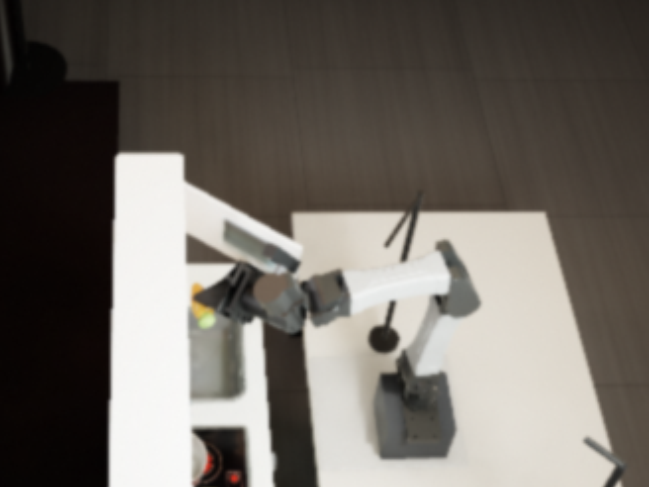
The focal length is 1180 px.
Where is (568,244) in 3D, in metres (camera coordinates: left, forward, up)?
(-0.718, 3.486, -0.003)

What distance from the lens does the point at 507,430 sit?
2.539m

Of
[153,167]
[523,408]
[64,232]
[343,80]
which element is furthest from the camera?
[343,80]

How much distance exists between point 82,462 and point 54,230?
2.460 feet

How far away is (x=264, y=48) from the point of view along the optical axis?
3.903 metres

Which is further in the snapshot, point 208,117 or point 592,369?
point 208,117

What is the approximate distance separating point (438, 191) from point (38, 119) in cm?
123.6

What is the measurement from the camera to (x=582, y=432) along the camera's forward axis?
2.557 m

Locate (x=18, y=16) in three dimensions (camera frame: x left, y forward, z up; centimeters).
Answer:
(92.2, 353.6, 68.3)

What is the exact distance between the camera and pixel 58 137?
353.9 centimetres

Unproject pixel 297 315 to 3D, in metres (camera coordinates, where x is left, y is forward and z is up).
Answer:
(0.046, 2.010, -0.123)

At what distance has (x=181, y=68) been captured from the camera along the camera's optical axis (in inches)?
149.60

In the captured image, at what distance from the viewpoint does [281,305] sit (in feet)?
6.473

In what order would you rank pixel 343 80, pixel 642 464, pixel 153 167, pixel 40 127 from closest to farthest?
1. pixel 153 167
2. pixel 642 464
3. pixel 40 127
4. pixel 343 80

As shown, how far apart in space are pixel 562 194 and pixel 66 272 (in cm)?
150.6

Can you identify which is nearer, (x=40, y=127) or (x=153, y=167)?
(x=153, y=167)

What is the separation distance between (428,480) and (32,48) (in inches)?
82.06

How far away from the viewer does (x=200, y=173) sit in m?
3.515

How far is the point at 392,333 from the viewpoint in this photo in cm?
265.8

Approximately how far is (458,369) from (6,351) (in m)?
1.193

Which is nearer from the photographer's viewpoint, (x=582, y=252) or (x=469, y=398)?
(x=469, y=398)

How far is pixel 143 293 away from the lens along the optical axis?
79.46 inches

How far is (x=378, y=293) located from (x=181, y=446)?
440mm
